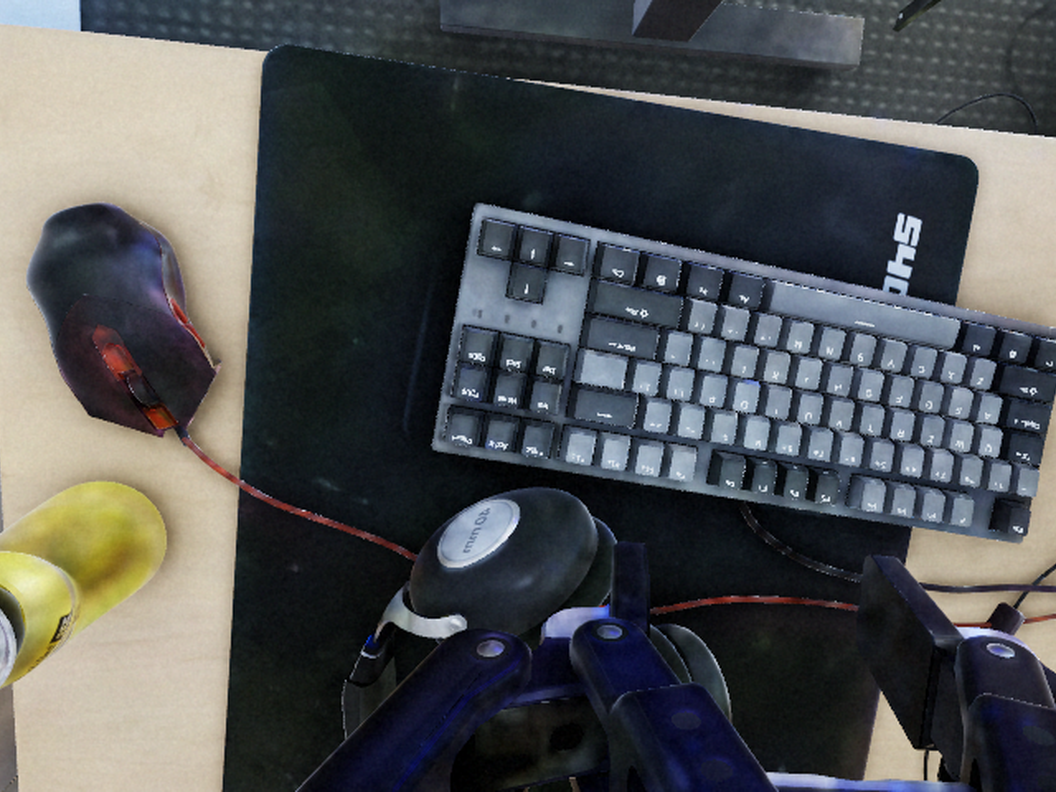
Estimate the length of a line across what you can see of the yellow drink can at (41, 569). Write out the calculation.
Actual span ≈ 6.0 cm
Edges: (9, 526), (86, 628)
Span in pixels = √((86 − 9)² + (628 − 526)²) = 128 px
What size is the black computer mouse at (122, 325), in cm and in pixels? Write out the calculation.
Actual span ≈ 11.7 cm
Edges: (72, 206), (167, 430)
Span in pixels = √((167 − 72)² + (430 − 206)²) = 243 px
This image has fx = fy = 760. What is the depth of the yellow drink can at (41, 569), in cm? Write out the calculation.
Distance from the camera = focal length × actual span ÷ span in pixels = 760 × 6.0 ÷ 128 = 35.6 cm
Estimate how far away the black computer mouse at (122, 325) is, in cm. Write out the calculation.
Distance from the camera = focal length × actual span ÷ span in pixels = 760 × 11.7 ÷ 243 = 36.6 cm
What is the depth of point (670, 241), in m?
0.432
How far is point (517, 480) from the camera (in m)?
0.442
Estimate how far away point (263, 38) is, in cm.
106.9
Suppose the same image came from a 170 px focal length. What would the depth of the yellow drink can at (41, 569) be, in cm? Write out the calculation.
Distance from the camera = focal length × actual span ÷ span in pixels = 170 × 6.0 ÷ 128 = 8.0 cm
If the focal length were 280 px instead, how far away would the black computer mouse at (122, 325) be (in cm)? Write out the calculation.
Distance from the camera = focal length × actual span ÷ span in pixels = 280 × 11.7 ÷ 243 = 13.5 cm
